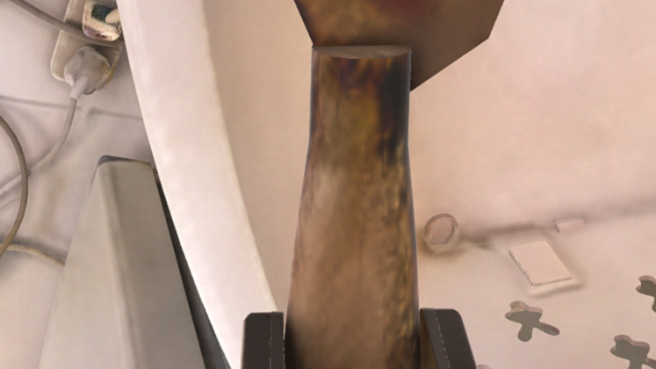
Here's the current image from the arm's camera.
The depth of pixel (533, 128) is 0.32 meters.
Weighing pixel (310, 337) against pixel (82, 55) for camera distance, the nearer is pixel (310, 337).
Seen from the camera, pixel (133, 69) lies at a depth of 0.18 meters.
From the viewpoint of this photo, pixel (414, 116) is 0.30 meters away.
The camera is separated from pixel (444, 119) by 0.30 meters.
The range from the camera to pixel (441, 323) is 0.13 meters.
